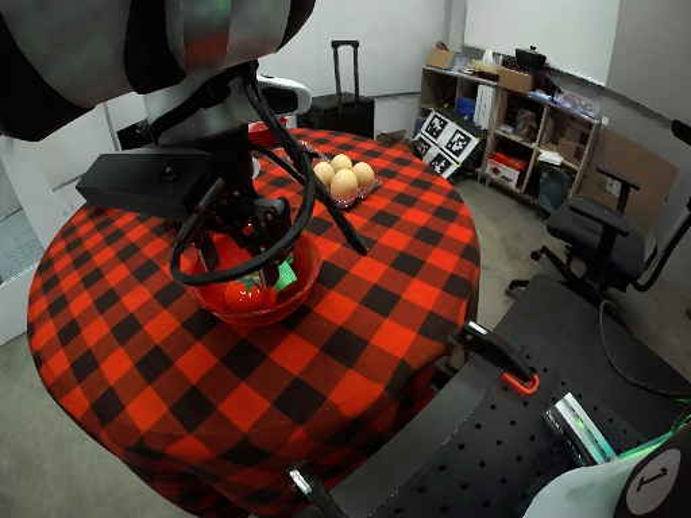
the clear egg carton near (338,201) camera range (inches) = 20.6
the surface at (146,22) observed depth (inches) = 2.8
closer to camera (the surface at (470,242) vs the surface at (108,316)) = surface at (108,316)
